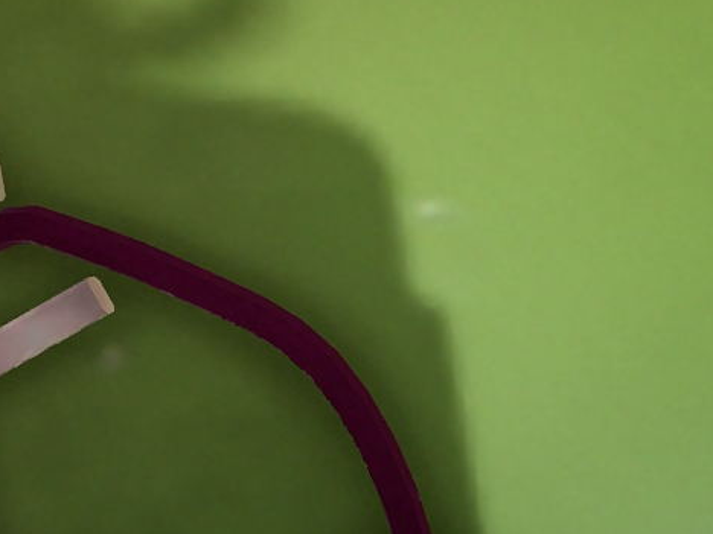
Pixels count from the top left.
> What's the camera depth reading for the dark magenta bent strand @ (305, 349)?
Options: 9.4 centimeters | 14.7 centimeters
9.4 centimeters
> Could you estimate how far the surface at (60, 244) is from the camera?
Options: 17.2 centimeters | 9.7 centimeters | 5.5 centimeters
9.7 centimeters
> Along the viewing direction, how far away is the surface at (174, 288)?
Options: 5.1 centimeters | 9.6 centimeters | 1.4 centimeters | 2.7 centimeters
9.6 centimeters
